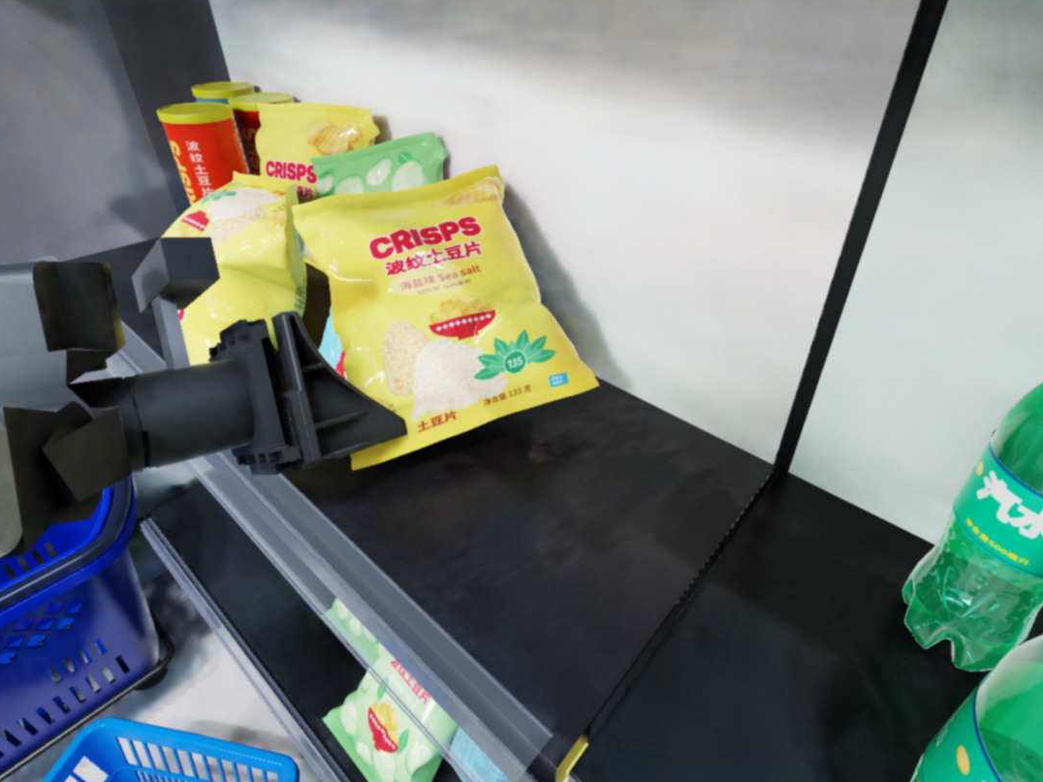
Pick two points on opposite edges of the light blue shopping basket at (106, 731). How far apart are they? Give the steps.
True size: about 27.4 cm
Opposite edges: (55, 764), (296, 764)
Size in pixels = 296 - 55 = 241 px
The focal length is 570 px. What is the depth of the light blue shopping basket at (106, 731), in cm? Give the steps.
Depth = focal length * true size / size in pixels = 570 * 27.4 / 241 = 64.8 cm
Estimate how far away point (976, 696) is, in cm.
18.5
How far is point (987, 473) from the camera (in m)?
0.286
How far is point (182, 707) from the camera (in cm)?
87.7
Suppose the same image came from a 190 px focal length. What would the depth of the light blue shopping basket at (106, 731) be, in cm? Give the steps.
Depth = focal length * true size / size in pixels = 190 * 27.4 / 241 = 21.6 cm
